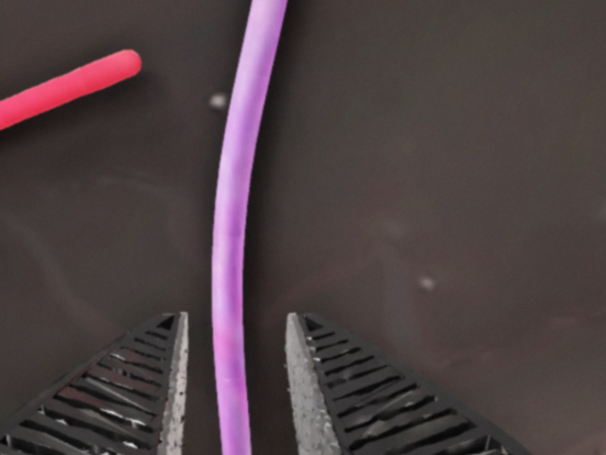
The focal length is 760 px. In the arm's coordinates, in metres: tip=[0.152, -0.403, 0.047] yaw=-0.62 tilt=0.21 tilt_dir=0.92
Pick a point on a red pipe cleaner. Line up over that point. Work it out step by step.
Red pipe cleaner: at (70, 90)
Where the gripper would land: (233, 290)
Error right in the picture ≈ -0.031 m
Error up in the picture ≈ 0.042 m
Picture right, in the arm's axes = (cos(yaw), sin(yaw)) = (cos(-0.62), sin(-0.62)) = (0.814, -0.581)
Picture up, in the arm's axes = (-sin(yaw), cos(yaw)) = (0.581, 0.814)
Move = error right · picture right + error up · picture up = -0.031 · (0.814, -0.581) + 0.042 · (0.581, 0.814) = (-0.001, 0.052) m
New position = tip + move = (0.152, -0.403) + (-0.001, 0.052) = (0.151, -0.351) m
Distance to move = √((-0.001)² + 0.052²) = 0.052 m
Lined up before moving (within 0.02 m)? 0.052 ≥ 0.02, so no
